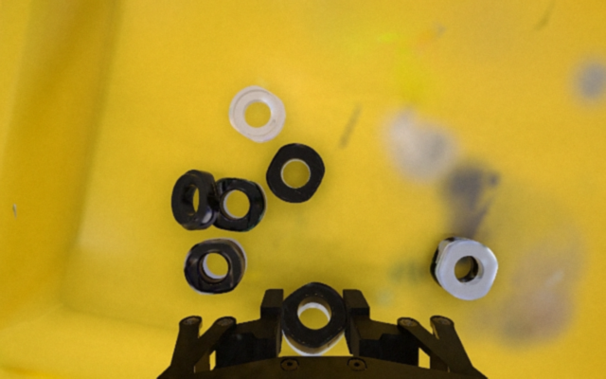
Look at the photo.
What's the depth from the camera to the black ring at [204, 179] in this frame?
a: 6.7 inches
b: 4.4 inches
b: 4.4 inches
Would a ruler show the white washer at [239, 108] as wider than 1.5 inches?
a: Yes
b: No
b: No
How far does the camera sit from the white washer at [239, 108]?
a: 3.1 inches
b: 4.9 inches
b: 4.9 inches
